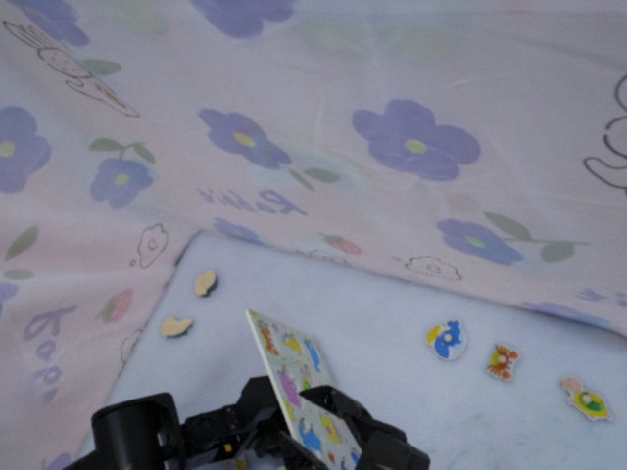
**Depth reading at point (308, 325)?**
Roughly 0.866m.

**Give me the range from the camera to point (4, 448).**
Roughly 0.715m.

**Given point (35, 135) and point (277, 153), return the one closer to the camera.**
Point (277, 153).

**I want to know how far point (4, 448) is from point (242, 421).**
Roughly 0.414m.

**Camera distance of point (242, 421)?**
Roughly 0.619m.

